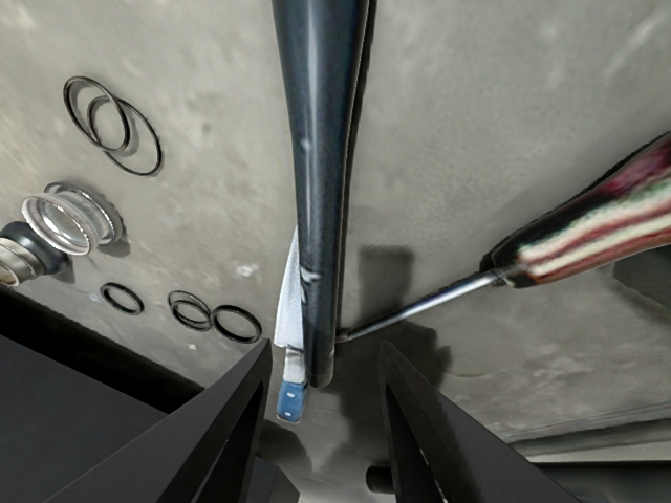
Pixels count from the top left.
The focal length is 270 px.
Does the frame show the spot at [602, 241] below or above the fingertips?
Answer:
above
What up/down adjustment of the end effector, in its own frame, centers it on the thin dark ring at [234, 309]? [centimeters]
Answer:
4.4 down
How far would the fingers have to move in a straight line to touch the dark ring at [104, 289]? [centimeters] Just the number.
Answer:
22.4
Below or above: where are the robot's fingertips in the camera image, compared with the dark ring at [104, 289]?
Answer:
below
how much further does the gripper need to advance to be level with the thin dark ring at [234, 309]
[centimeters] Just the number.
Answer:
8.6
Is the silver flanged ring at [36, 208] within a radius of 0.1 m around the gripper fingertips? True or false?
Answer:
false
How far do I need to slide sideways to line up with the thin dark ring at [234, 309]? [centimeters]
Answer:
7.2 left
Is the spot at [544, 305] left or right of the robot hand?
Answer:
right
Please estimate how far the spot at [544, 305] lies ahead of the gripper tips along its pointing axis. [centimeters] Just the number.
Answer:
3.8
